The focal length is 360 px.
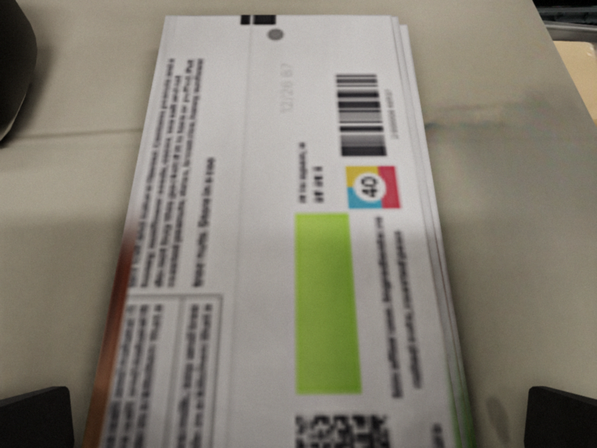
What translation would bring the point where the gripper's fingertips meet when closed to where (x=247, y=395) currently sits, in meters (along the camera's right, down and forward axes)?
(-0.011, -0.002, 0.004)

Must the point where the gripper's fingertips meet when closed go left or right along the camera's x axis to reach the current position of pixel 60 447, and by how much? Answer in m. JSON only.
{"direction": "left", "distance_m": 0.046}

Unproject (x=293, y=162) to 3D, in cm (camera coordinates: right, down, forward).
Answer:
(-0.1, -1.7, 10.2)

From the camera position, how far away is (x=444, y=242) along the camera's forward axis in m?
0.11

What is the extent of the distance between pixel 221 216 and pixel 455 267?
0.07 metres

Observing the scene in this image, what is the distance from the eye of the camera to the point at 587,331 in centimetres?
9.8

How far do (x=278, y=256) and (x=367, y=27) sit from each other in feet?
0.28

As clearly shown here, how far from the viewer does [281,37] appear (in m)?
0.12

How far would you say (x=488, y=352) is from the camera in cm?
9.5

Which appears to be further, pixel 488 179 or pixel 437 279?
pixel 488 179

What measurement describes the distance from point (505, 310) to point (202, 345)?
81mm

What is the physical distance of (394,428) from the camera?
0.08m

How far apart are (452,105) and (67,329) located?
0.457 feet

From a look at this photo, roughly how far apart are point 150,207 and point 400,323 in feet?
0.23

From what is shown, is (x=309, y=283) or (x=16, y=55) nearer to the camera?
(x=309, y=283)

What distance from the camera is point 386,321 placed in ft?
0.28

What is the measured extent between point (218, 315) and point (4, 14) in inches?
4.37

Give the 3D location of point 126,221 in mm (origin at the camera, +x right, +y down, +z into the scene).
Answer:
(-45, -1, 94)

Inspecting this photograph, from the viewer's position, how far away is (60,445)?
0.231 feet

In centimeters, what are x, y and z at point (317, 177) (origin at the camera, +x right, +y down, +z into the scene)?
(0.5, -1.3, 10.0)

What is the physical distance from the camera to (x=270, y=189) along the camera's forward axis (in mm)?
98

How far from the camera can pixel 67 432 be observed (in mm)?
73

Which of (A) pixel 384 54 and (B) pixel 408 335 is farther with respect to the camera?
(A) pixel 384 54

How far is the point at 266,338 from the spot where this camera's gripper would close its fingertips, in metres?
0.02
